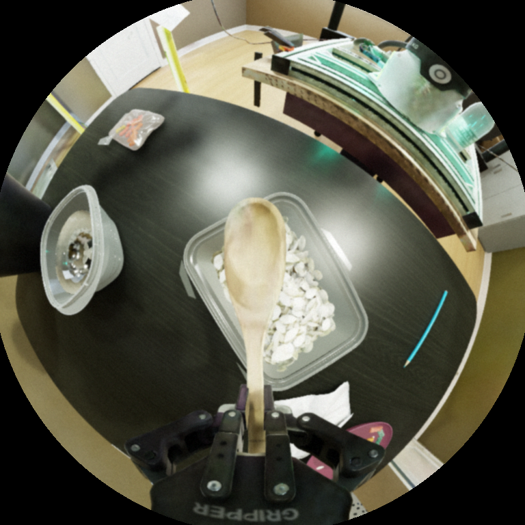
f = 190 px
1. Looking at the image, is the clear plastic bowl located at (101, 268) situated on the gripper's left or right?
Left
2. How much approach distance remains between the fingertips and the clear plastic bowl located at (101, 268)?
Approximately 0.014 m
